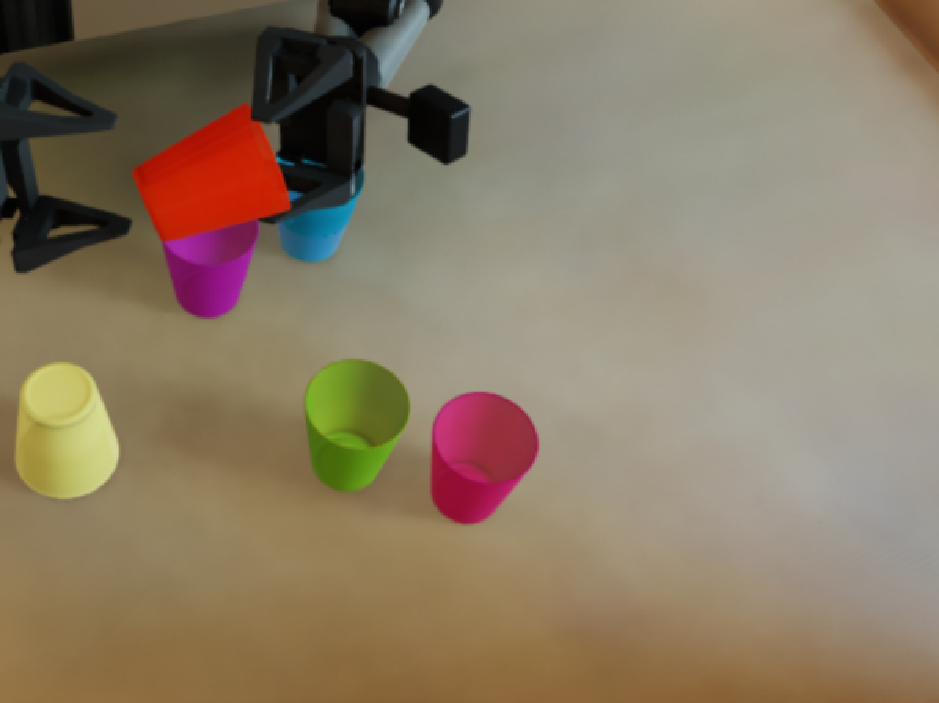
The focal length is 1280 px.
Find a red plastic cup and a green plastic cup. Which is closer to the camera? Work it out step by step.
Red plastic cup: at (201, 176), depth ≈ 81.8 cm
Green plastic cup: at (338, 407), depth ≈ 97.9 cm
Depths: 81.8 < 97.9
Closer: red plastic cup
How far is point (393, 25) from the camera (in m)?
0.938
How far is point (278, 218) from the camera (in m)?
0.868
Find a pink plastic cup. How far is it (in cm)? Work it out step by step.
Position in the image: (476, 443)
Opposite edges: (482, 520), (486, 392)
Apparent size = sqrt((486 - 482)^2 + (520 - 392)^2) = 128 px
Actual size ≈ 9.9 cm
Depth = focal length * actual size / apparent size = 1280 * 9.9 / 128 = 99.0 cm
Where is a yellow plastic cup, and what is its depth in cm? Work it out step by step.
Position in the image: (57, 419)
Opposite edges: (17, 430), (113, 430)
Apparent size = 113 - 17 = 96 px
Actual size ≈ 6.9 cm
Depth = focal length * actual size / apparent size = 1280 * 6.9 / 96 = 92.0 cm
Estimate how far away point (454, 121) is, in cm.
86.6
